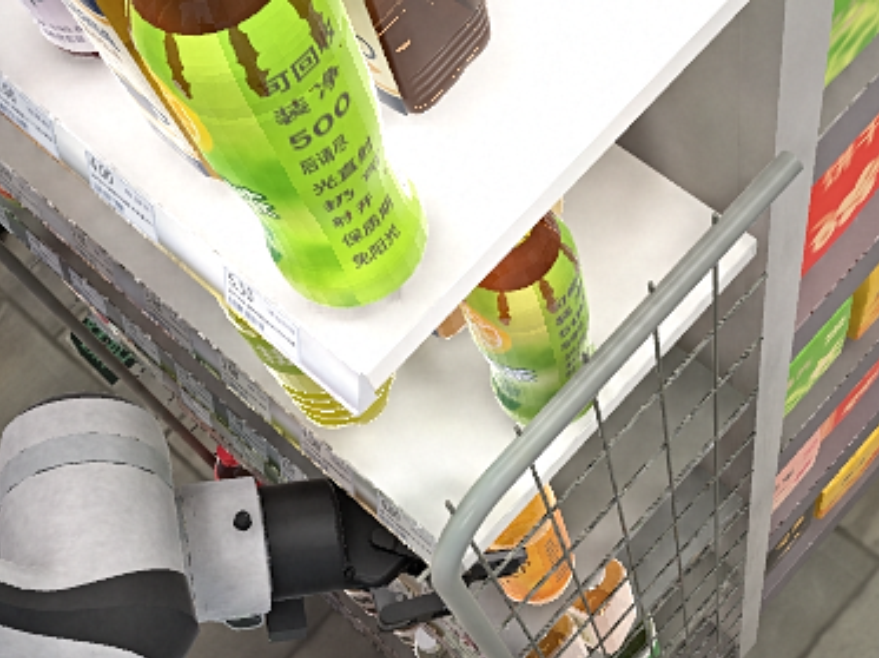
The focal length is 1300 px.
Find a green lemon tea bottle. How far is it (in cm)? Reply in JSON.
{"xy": [312, 152], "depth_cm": 42.9}
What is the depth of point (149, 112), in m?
0.532
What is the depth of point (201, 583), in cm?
79.2
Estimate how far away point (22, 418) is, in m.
0.722
